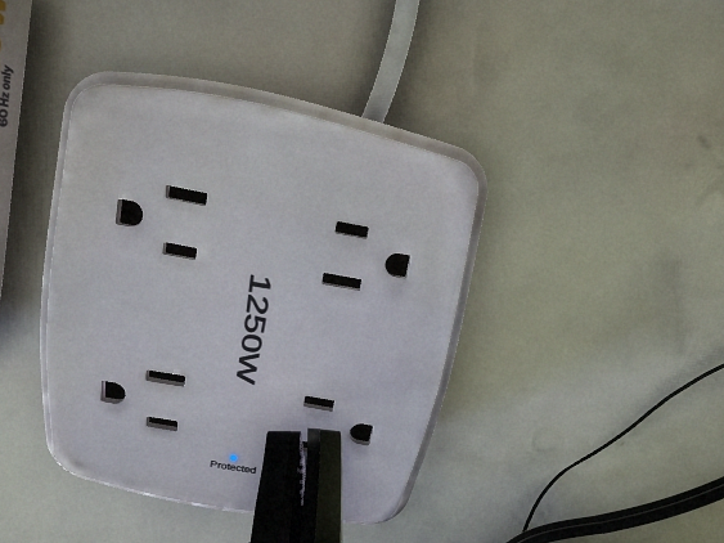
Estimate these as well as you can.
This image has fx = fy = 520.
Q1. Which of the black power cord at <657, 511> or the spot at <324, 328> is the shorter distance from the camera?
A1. The spot at <324, 328>.

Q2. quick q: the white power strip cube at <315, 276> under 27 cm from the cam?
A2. Yes.

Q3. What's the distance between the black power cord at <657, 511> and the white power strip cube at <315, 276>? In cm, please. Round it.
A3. Around 12 cm.

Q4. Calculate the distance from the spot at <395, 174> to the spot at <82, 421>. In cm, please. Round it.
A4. Around 10 cm.

